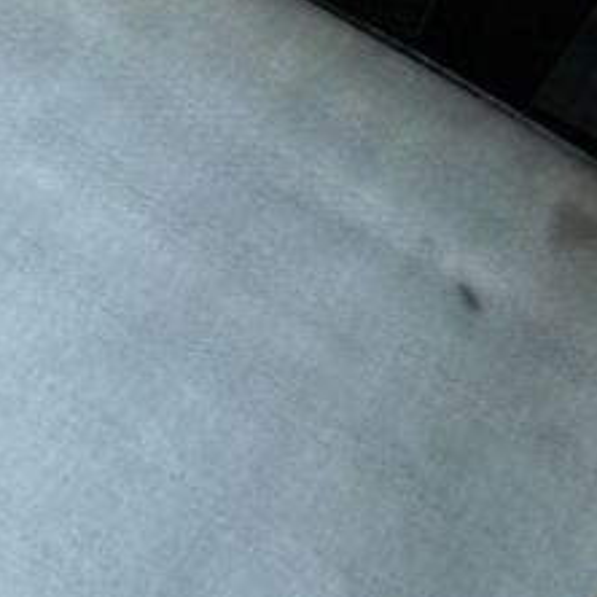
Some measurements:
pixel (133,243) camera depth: 56.1 centimetres.
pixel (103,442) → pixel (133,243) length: 7.4 centimetres.
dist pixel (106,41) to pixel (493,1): 27.6 centimetres.
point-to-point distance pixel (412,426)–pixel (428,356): 2.8 centimetres.
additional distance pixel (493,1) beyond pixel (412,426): 23.4 centimetres.
